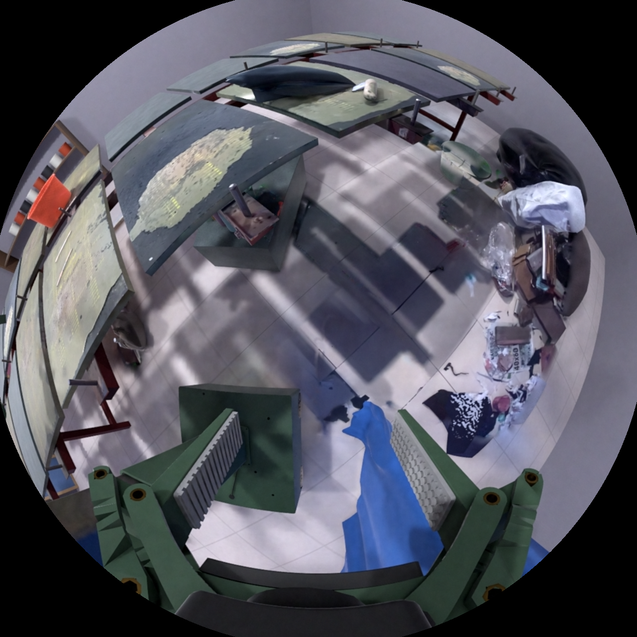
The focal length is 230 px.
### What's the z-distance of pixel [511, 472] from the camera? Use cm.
92.6 centimetres

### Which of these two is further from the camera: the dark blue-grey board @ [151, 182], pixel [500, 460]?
pixel [500, 460]

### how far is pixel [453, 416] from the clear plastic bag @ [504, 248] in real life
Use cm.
116.3 centimetres

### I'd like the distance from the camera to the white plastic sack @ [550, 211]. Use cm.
77.1 centimetres

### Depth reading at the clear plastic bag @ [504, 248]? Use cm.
113.7 centimetres

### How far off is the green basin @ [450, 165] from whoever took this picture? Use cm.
124.6 centimetres

